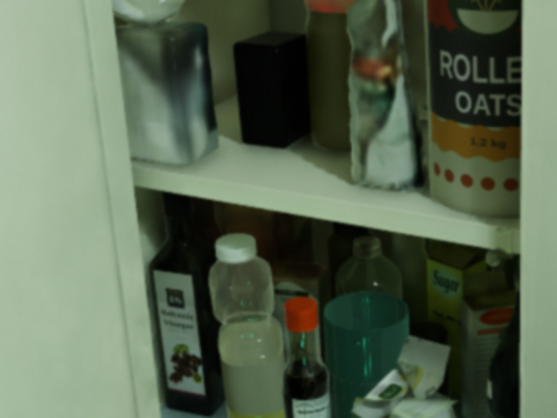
depth of point 324,14
I need it in centimeters. Estimated at 105.3 cm.
Looking at this photo, what's the depth of the crumpled silvery bag at 384,107? I need it in centimeters. Its depth is about 96.9 cm.
Who's closer to the camera, point 541,273 or the dark sauce bottle at 297,393? Point 541,273 sits closer.
Quick one: point 402,226 or point 472,265, which is farther out from the camera? Point 472,265, by depth.
